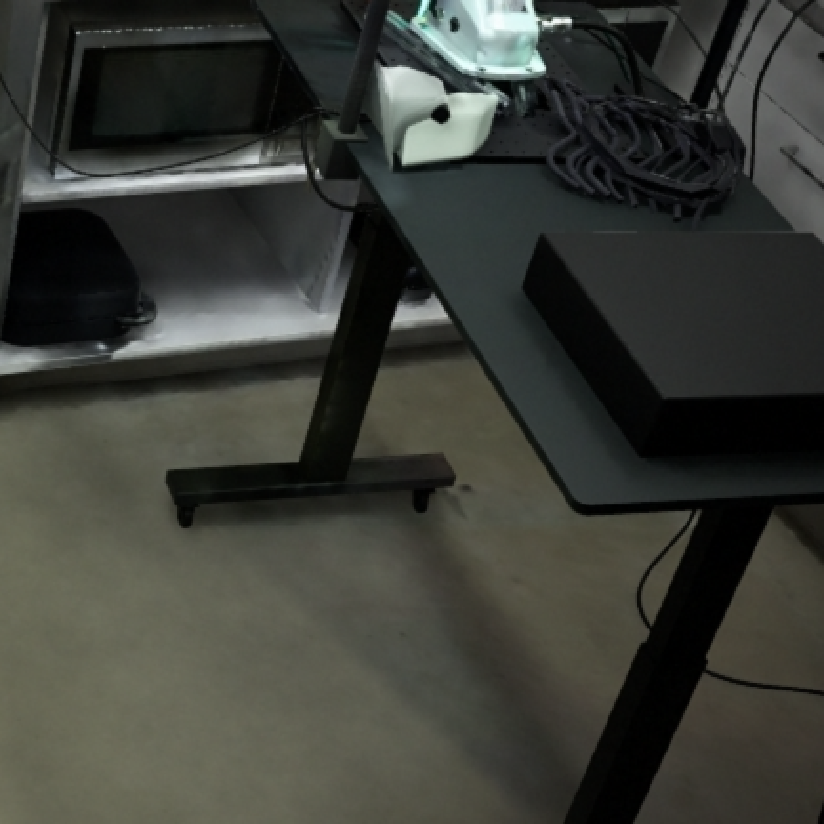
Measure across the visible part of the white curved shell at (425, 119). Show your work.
Physical size ≈ 12.7 cm
Opposite edges: (413, 165), (437, 78)
Apparent size = sqrt((437 - 413)^2 + (165 - 78)^2) = 90 px
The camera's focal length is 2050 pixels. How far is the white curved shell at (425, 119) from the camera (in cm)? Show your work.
Depth = focal length * physical size / apparent size = 2050 * 12.7 / 90 = 289.3 cm
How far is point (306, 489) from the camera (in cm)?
366.7
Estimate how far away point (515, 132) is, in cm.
289.0
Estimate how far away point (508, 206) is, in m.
2.742
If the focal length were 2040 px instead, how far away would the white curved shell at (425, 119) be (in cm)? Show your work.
Depth = focal length * physical size / apparent size = 2040 * 12.7 / 90 = 287.9 cm
